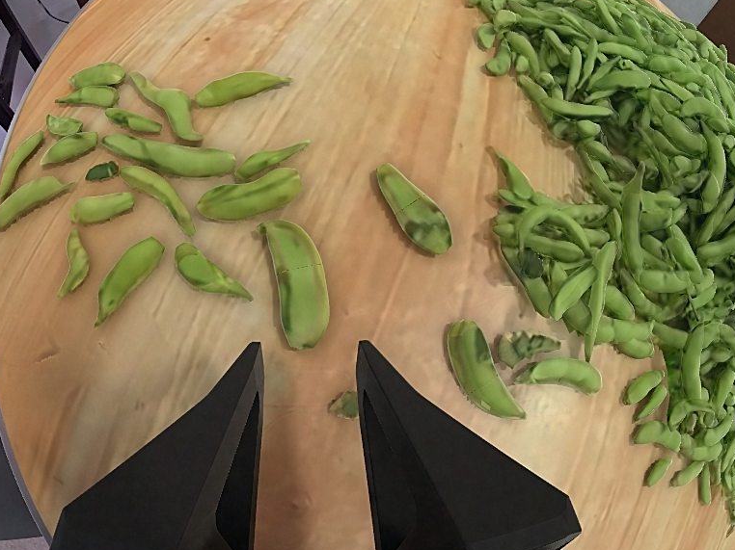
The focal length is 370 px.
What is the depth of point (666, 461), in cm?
12.1
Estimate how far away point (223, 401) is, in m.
0.07
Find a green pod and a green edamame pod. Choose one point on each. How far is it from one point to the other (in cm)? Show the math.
Green pod: pixel (28, 196), depth ≈ 16.1 cm
Green edamame pod: pixel (305, 285), depth ≈ 15.1 cm
Difference in the image plane ≈ 16.4 cm
Depth difference = 16.1 − 15.1 = 1.0 cm
Straight-line distance = √(difference in the image plane² + depth difference²) = √(16.4² + 1.0²) = 16.4 cm
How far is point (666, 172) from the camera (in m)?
0.15
